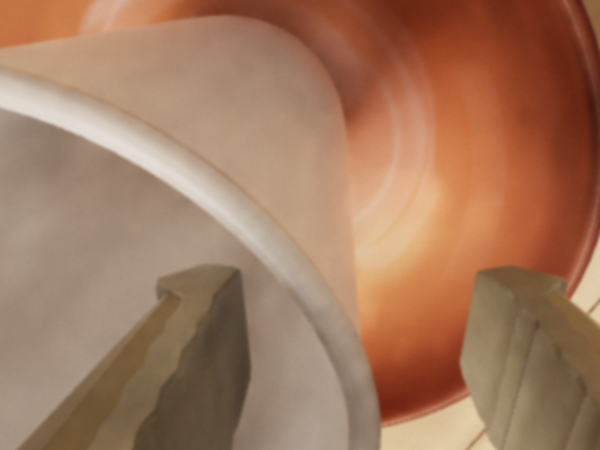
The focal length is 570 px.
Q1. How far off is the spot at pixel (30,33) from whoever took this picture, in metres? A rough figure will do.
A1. 0.18 metres.

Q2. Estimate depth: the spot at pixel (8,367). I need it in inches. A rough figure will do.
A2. 5 inches.

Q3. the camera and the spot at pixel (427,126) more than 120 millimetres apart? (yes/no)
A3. Yes.

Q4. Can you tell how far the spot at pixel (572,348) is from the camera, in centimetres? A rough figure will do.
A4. 8 centimetres.

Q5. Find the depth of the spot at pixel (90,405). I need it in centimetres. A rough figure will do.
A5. 7 centimetres.

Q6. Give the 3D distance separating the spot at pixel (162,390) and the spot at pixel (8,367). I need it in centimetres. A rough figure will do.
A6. 8 centimetres.

